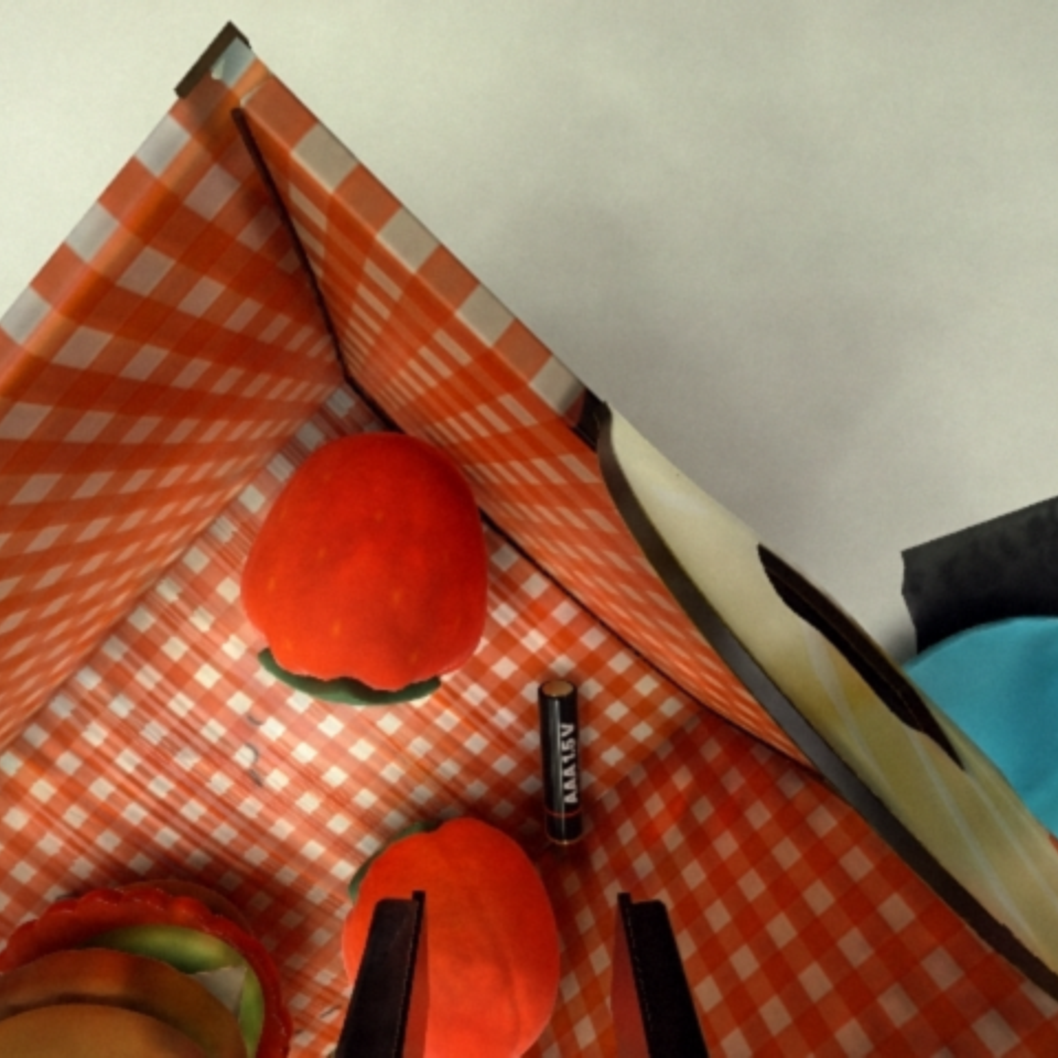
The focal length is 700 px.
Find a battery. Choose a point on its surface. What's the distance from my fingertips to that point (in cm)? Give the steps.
Where the fingertips would meet: pixel (519, 944), depth ≈ 10.4 cm
Battery: pixel (558, 823), depth ≈ 18.4 cm
Ahead = object depth - fingertip depth = 18.4 - 10.4 = 8.0 cm
Right of the fingertips ≈ 1.2 cm
Down from the fingertips ≈ 1.5 cm
Distance = √(ahead² + right² + down²) = √(8.0² + 1.2² + 1.5²) = 8.2 cm
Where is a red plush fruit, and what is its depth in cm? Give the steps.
Position in the image: (364, 538)
Edge pixels: (363, 434), (363, 704)
Apparent span = 704 - 434 = 270 px
Actual span ≈ 5.0 cm
Depth = focal length × actual span / apparent span = 700 × 5.0 / 270 = 13.0 cm
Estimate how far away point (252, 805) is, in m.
0.185
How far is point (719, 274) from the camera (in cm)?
16.9
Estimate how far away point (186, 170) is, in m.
0.067
